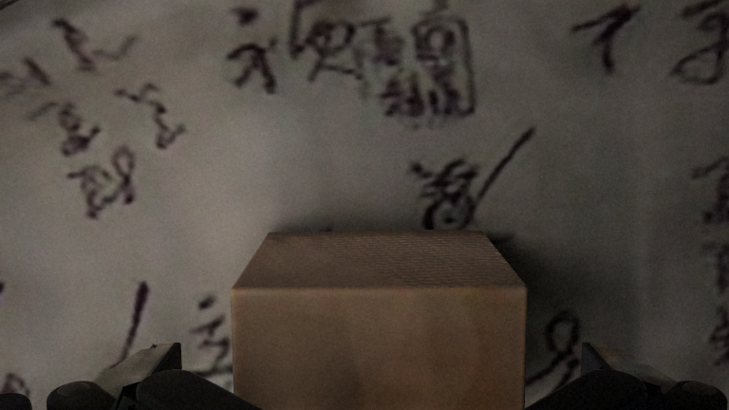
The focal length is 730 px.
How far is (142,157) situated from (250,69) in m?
0.041

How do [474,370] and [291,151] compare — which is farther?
[291,151]

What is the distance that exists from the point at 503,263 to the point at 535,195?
0.043 meters

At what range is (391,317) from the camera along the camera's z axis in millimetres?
146

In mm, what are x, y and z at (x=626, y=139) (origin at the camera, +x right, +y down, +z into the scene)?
(70, -18, 195)

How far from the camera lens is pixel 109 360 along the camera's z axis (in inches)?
8.10

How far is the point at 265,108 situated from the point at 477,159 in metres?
0.059

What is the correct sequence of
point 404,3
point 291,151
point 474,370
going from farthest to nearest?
point 291,151 → point 404,3 → point 474,370

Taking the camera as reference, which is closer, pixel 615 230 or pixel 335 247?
pixel 335 247

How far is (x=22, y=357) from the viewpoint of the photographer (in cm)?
20.8

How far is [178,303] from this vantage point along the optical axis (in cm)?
20.5

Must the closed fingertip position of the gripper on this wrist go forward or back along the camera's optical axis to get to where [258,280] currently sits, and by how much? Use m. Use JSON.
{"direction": "back", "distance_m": 0.037}

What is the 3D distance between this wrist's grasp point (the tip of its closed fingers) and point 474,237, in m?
0.039

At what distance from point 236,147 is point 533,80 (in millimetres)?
81

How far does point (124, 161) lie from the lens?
19.9 cm

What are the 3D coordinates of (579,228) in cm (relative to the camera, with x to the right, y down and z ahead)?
(5.9, 0.6, 20.1)

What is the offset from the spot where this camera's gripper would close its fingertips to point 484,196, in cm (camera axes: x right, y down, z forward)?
(2.9, -4.0, 1.3)

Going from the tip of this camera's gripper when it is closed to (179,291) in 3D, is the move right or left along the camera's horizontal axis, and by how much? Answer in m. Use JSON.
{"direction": "left", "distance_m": 0.056}

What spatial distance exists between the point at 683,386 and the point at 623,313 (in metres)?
0.074

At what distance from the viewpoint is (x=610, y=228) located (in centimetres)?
20.1

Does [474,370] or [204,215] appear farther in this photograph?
[204,215]

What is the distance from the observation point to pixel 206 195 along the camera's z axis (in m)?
0.201

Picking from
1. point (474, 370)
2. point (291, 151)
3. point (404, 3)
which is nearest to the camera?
point (474, 370)

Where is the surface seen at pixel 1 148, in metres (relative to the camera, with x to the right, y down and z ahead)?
(-0.096, -0.015, 0.193)

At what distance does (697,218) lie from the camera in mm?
200

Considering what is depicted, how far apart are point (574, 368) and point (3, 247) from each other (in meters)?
0.164

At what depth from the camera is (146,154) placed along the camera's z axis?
0.651ft
